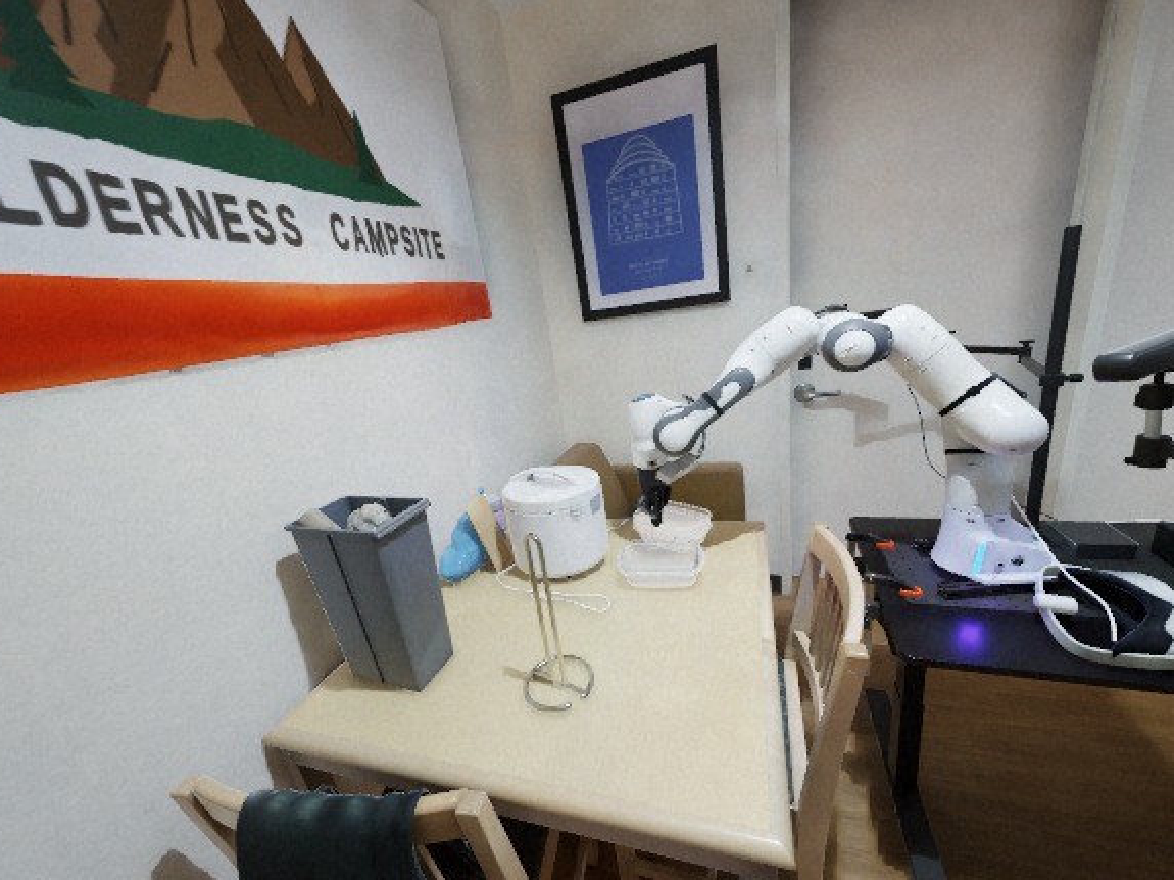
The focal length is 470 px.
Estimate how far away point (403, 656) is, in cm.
87.8
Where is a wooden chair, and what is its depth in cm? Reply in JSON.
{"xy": [832, 642], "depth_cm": 99.8}
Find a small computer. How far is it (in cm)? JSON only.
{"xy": [1081, 540], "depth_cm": 106.3}
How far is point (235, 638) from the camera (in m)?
0.832
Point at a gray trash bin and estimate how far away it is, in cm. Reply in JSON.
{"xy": [378, 589], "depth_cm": 83.0}
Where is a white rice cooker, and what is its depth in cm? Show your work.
Location: (568, 546)
Edges: (548, 467), (564, 577)
Span in pixels = sqrt((564 - 548)^2 + (577 - 467)^2) = 111 px
True span: about 28.3 cm
Distance from the camera = focal length * true span / span in pixels = 470 * 28.3 / 111 = 119.8 cm
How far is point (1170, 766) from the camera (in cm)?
131.3
